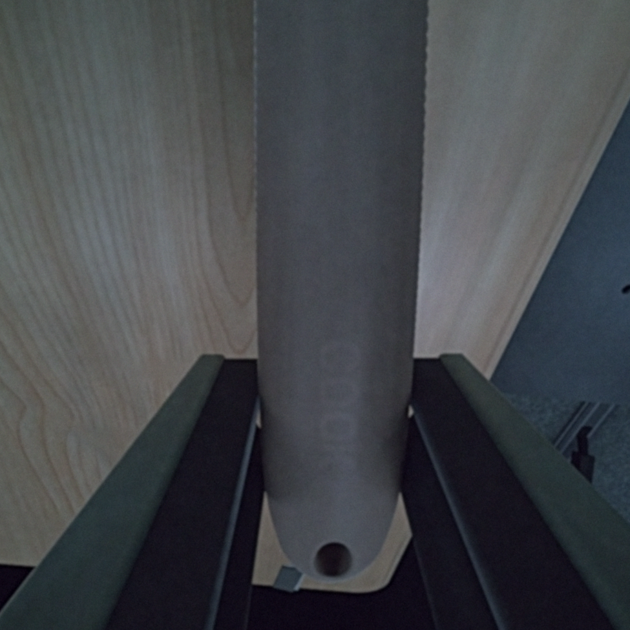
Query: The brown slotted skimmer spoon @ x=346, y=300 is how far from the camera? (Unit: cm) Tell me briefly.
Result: Depth: 5 centimetres.
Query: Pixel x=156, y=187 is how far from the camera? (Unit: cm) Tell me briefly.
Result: Depth: 15 centimetres.
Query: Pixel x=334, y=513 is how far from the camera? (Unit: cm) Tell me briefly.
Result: Depth: 6 centimetres.
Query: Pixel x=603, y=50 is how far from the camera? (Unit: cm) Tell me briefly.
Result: Depth: 12 centimetres.
